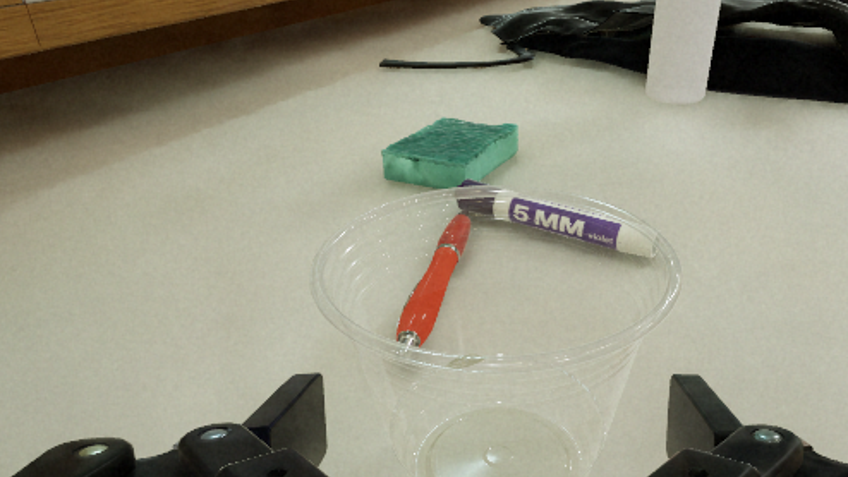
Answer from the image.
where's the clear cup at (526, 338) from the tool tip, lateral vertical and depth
10 mm right, 0 mm up and 53 mm forward.
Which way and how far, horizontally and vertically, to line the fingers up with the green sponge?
26 mm left and 60 mm up.
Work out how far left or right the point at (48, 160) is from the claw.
315 mm left.
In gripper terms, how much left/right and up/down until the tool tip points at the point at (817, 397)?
119 mm right and 24 mm down.
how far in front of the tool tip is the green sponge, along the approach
Approx. 240 mm.
